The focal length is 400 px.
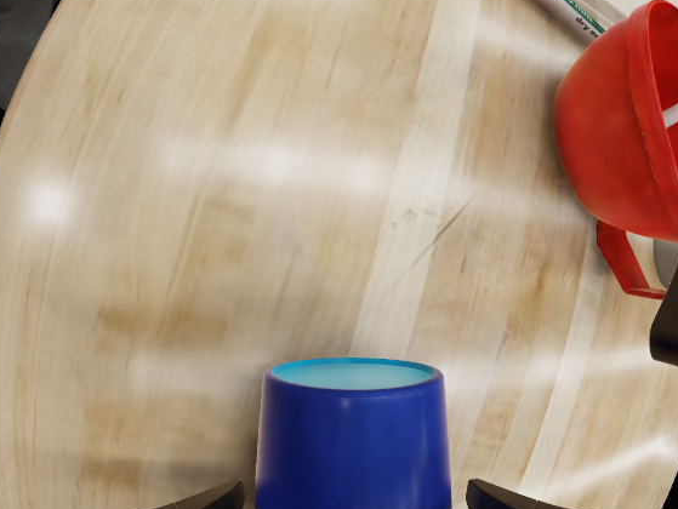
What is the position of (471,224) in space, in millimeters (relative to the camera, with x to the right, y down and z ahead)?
(63, -14, 182)

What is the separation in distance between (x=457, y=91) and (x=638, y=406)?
0.886 ft

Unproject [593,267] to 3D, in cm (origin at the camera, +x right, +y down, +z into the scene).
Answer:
(15.6, 0.7, 20.9)

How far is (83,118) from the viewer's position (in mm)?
134

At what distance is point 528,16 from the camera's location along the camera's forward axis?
0.20 meters

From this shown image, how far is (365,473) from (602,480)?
0.845 ft

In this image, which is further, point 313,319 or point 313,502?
point 313,319

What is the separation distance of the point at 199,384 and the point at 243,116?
11.0 centimetres

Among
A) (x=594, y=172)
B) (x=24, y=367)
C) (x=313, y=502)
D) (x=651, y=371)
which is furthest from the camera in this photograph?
(x=651, y=371)

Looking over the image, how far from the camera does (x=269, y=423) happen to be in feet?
0.37

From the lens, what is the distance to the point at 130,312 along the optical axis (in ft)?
0.46

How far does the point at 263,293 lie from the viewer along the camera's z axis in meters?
0.16

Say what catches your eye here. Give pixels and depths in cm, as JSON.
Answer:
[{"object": "green marker", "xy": [558, 4], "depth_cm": 18.9}]

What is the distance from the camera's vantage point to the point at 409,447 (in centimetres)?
10.2

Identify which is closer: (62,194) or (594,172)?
(62,194)

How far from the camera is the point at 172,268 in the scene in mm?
146

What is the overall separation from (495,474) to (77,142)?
0.874 ft

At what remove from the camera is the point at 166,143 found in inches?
5.68
